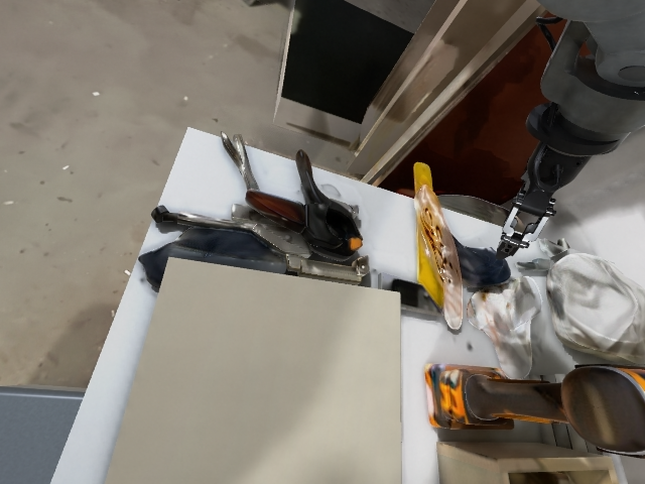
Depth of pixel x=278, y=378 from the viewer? 0.315 metres
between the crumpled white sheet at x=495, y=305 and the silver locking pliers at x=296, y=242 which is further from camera The crumpled white sheet
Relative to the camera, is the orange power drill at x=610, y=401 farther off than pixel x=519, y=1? Nope
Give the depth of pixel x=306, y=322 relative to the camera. 0.343 metres
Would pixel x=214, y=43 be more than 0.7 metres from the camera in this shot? Yep
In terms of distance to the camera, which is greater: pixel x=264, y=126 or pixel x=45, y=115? Pixel x=264, y=126
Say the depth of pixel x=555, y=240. 0.956 metres
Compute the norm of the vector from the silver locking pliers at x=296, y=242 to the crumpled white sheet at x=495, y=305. 0.348 metres
